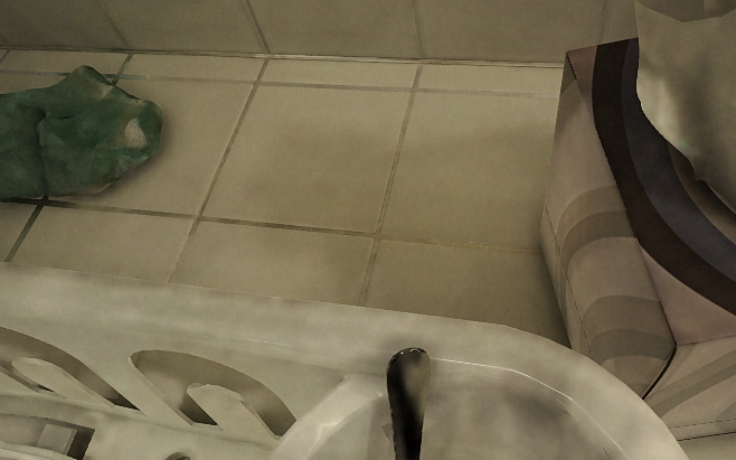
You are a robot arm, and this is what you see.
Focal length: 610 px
| the green cloth at 67,147 depth (from camera) | 39.5 cm. |
| relative depth the spot at pixel 101,339 wrt the spot at pixel 651,18 | 4.8 cm. |
| d(the green cloth at 67,147, the white dish rack at 492,423) | 32.5 cm. |
| distance camera to the white dish rack at 492,423 | 19.2 cm. |
| the spot at pixel 317,363 distance from lens | 18.8 cm. |
| nearer of the spot at pixel 321,76 and the spot at pixel 571,163 | The spot at pixel 571,163. |
| the spot at pixel 101,339 ↔ the spot at pixel 317,363 distance | 7.9 cm. |
